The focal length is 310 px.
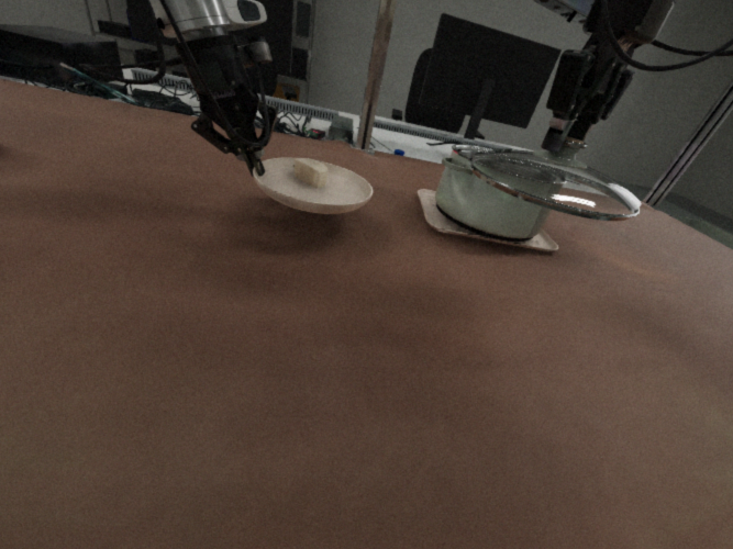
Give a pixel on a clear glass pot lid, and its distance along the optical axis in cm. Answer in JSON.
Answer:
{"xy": [591, 186], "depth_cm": 35.2}

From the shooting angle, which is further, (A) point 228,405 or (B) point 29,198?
(B) point 29,198

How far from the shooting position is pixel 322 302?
416 millimetres

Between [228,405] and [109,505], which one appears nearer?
[109,505]

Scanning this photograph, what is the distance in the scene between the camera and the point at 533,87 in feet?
4.875

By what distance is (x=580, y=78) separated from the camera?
12.75 inches

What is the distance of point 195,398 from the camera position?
0.289 m

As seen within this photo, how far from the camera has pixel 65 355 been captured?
0.984 ft

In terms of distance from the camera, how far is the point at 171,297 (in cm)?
37.7

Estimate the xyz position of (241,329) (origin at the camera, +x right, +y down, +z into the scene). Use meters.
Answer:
(-0.136, 0.061, 0.357)

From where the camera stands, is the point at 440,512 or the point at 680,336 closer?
the point at 440,512

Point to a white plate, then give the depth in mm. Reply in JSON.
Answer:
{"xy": [335, 200], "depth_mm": 544}

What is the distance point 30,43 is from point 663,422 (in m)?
1.653

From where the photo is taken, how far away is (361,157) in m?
0.970

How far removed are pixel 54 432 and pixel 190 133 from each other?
0.793m

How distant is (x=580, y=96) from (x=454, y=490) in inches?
17.11

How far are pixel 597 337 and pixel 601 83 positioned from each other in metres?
0.347

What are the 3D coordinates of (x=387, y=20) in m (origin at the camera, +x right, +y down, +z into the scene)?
(0.060, -0.674, 0.824)

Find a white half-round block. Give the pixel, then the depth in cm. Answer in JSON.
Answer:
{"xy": [302, 168], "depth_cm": 56.4}

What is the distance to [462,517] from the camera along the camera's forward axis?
0.815ft
